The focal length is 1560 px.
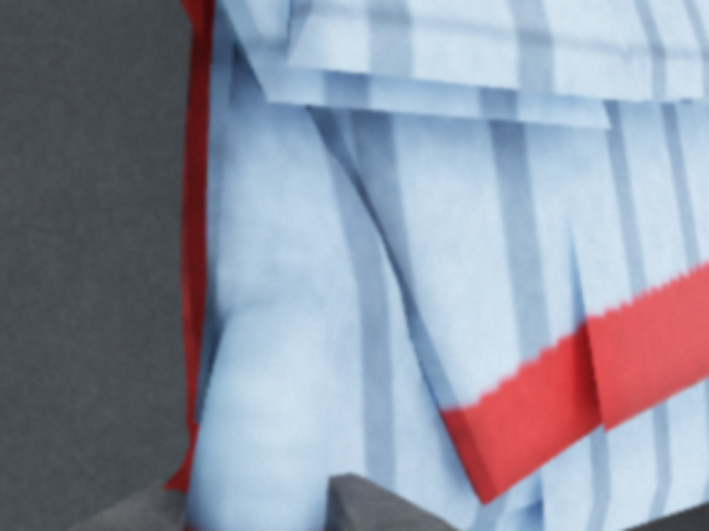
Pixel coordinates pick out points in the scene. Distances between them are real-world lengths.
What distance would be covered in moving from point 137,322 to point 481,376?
171mm

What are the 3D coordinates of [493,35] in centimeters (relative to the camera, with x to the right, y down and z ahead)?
(1.6, -2.7, 18.4)

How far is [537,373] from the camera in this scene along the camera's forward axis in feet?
0.666

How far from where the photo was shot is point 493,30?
185 mm

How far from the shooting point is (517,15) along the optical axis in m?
0.189

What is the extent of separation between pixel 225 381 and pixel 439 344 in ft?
0.155

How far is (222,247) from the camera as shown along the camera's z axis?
0.542ft

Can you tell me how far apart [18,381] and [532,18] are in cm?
20.9

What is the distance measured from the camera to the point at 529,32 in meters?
0.189

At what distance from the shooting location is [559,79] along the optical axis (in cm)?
19.3

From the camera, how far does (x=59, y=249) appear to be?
362mm

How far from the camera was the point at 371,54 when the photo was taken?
0.558 feet

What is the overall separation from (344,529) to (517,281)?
0.232 ft

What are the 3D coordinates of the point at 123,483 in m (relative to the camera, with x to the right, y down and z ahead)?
(-0.053, 0.050, 0.353)

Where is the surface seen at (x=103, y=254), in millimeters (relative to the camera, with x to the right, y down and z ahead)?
(-58, -2, 357)

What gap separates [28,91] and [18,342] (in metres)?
0.059

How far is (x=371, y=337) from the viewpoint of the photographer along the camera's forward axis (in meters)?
0.178
